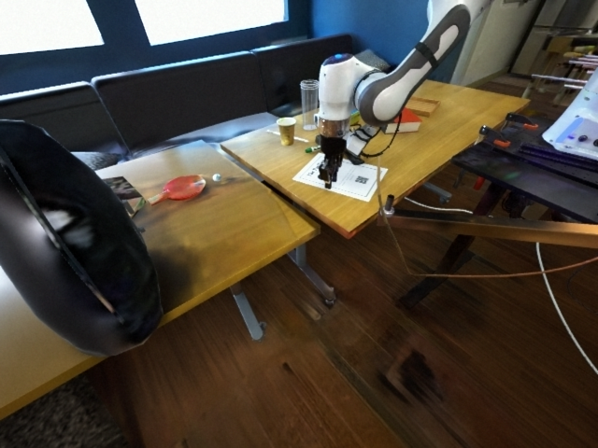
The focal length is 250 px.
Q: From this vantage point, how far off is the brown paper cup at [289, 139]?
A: ~105.6 cm
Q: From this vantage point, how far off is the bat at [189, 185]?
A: ~84.5 cm
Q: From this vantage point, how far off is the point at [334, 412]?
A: ~100.2 cm
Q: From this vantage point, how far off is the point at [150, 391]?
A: ~106.7 cm
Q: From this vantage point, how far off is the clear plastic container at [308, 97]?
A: ~108.0 cm
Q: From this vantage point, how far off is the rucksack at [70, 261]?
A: ~37.2 cm
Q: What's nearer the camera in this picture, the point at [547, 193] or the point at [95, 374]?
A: the point at [547, 193]
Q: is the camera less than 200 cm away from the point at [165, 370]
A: yes
